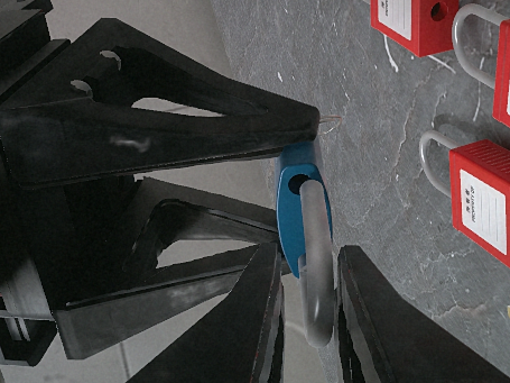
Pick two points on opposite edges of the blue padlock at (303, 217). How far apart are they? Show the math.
Real size ≈ 5.3 cm
Edges: (293, 143), (322, 347)
Size in the image = √((322 − 293)² + (347 − 143)²) = 206 px
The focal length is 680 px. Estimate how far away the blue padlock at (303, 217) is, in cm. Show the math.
Depth = focal length × real size / size in the image = 680 × 5.3 / 206 = 17.5 cm
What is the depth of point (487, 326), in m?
0.337
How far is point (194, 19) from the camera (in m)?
0.809
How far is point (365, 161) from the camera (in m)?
0.433
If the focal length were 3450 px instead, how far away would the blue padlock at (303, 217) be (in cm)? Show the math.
Depth = focal length × real size / size in the image = 3450 × 5.3 / 206 = 88.8 cm
